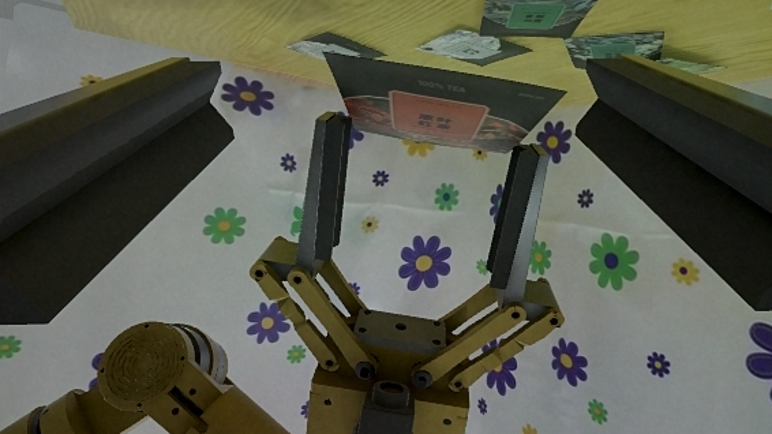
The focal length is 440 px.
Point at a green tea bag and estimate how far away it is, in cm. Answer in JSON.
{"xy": [499, 3], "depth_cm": 32.0}
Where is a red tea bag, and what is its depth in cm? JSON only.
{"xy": [480, 119], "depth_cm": 17.2}
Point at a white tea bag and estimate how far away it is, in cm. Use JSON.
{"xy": [499, 49], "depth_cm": 42.3}
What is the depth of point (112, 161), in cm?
7.3
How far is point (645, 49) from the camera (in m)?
0.385
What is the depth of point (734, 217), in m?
0.064
